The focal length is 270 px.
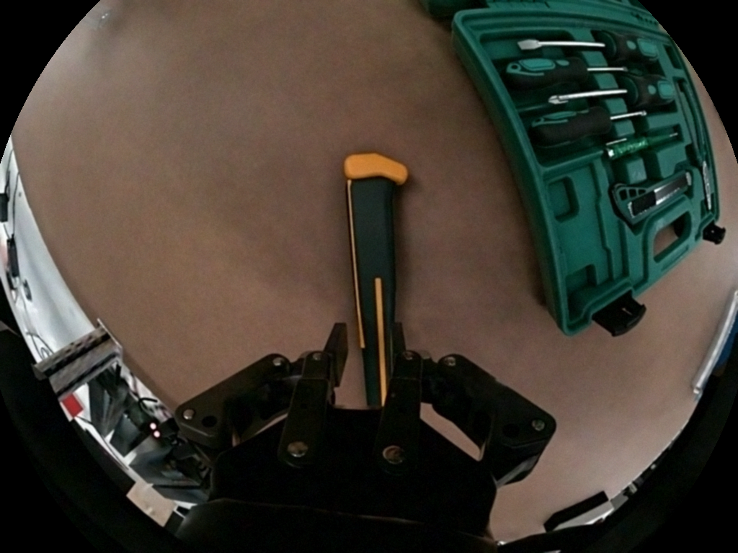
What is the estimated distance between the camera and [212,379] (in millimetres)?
234

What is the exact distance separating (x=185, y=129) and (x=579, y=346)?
0.42m

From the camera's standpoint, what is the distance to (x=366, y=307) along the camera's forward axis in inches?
7.01

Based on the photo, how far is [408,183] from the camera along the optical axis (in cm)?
17.7

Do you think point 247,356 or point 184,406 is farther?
point 247,356

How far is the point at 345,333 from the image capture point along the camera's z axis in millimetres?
155

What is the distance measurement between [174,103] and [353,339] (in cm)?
27.6

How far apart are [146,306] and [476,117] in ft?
1.18

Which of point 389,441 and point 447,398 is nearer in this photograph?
point 389,441

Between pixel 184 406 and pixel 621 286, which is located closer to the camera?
pixel 184 406

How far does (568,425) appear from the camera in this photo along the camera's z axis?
9.07 inches

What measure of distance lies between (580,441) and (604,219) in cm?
31.7

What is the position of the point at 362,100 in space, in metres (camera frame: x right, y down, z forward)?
(-0.005, -0.127, 0.162)

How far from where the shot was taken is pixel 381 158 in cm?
15.2

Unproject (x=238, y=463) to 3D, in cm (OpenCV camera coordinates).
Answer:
(-3.8, 5.4, 5.7)

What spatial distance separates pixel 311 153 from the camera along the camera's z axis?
0.17 metres

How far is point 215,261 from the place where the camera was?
20.0cm

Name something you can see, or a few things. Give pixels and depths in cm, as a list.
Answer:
- green toolbox [623, 147]: 12.0 cm
- hammer [363, 229]: 16.5 cm
